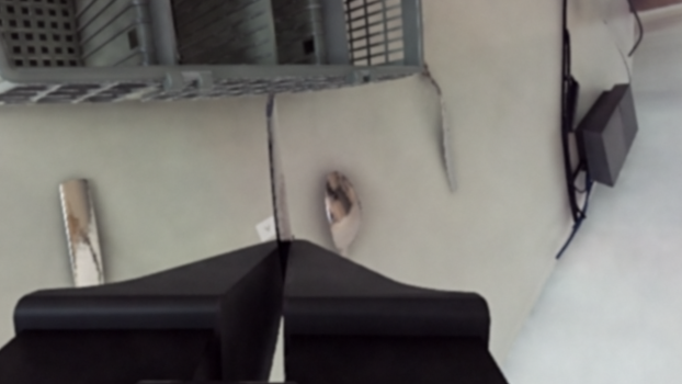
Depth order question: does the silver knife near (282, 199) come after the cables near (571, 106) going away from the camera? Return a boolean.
false
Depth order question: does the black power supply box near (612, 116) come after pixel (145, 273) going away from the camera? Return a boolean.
true
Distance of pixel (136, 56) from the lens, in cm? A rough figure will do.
17 cm
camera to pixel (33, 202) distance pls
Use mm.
223 mm
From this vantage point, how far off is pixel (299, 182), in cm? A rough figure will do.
35 cm
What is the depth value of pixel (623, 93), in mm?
891 mm
